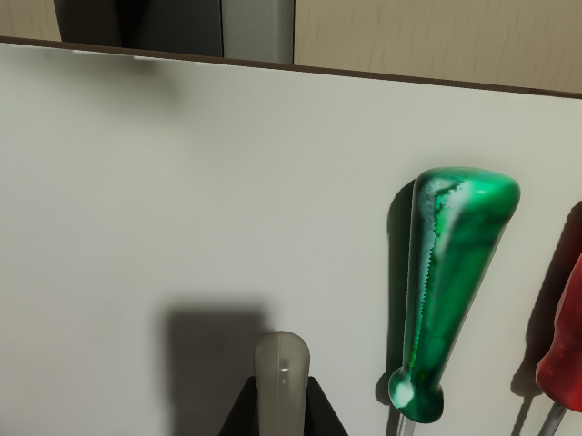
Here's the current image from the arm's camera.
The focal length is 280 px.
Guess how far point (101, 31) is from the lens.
53.6 cm
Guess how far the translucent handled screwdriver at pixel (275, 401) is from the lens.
7.2 cm
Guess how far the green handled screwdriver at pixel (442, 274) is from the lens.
8.6 cm
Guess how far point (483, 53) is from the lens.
76.3 cm
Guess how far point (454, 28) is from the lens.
74.1 cm
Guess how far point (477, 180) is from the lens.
7.6 cm
